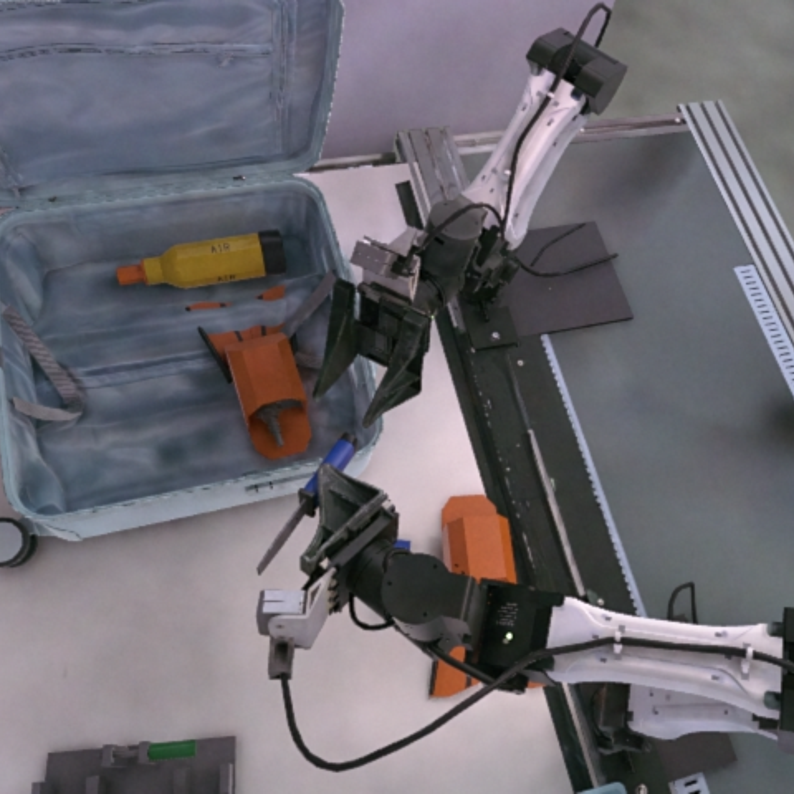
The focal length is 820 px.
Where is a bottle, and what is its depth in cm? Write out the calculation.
Pixel: (176, 268)
Edges: (145, 270), (284, 250)
Size in the image = √((284 - 145)² + (270 - 250)²) = 140 px
Real size ≈ 18.2 cm
Depth = focal length × real size / size in the image = 820 × 18.2 / 140 = 106.6 cm
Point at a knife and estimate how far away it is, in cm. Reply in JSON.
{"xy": [308, 498], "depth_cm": 78.3}
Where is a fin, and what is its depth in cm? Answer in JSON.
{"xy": [245, 361], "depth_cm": 102.0}
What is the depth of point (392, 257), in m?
0.78
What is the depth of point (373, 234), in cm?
124.1
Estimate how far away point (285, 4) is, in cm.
77.3
